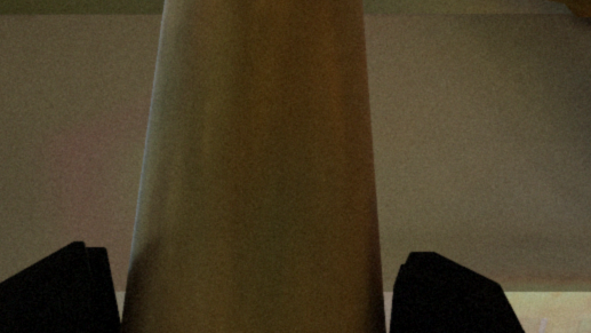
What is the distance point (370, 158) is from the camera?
137mm

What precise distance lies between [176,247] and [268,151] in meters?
0.015

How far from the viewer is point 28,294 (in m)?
0.116

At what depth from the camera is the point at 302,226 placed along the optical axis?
0.385ft

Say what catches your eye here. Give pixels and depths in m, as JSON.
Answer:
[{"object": "tall wooden cylinder", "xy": [255, 192], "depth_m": 0.119}]

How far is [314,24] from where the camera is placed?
142 mm

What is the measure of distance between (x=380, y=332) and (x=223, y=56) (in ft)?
0.128

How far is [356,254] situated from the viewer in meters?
0.120

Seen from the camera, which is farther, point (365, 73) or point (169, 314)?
point (365, 73)

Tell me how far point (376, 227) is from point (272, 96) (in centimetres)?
1.9

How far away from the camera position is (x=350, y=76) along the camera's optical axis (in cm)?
14.0

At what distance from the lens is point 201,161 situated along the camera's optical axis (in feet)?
0.407

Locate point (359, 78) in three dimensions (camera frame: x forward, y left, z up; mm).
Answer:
(143, -8, 11)

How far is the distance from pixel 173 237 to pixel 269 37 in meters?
0.031

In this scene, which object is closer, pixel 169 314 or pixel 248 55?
pixel 169 314

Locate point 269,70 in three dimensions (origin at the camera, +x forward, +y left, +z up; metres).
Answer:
(0.133, 0.003, 0.011)

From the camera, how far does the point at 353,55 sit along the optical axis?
5.69 inches
